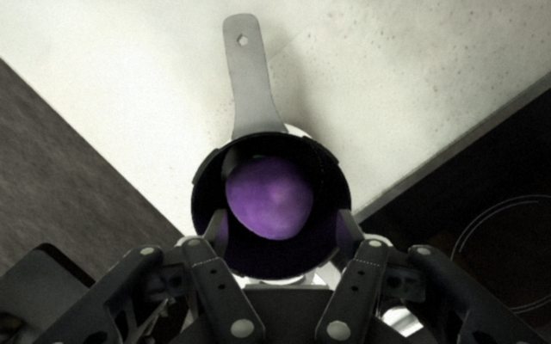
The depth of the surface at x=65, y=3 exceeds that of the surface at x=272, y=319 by 15.1 centimetres.
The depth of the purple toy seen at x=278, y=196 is 22.6 centimetres.
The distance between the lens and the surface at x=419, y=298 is 12.1 centimetres.
